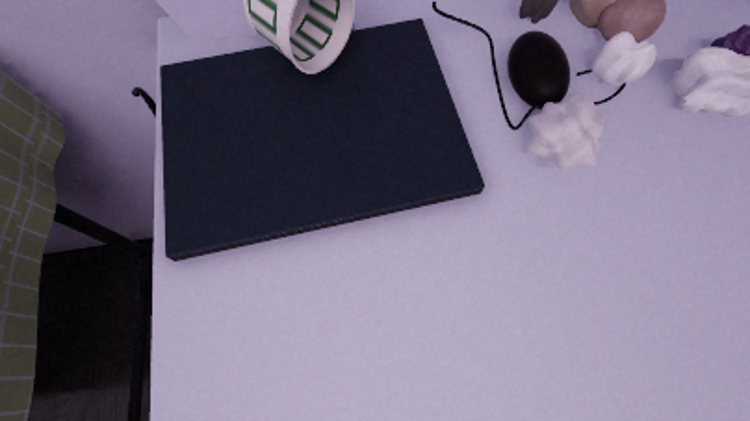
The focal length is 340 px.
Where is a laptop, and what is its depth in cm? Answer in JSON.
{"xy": [273, 162], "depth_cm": 33.9}
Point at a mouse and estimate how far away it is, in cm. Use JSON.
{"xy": [533, 67], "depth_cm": 35.8}
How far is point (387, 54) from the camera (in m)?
0.384
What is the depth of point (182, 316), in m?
0.305
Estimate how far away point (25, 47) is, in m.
0.452
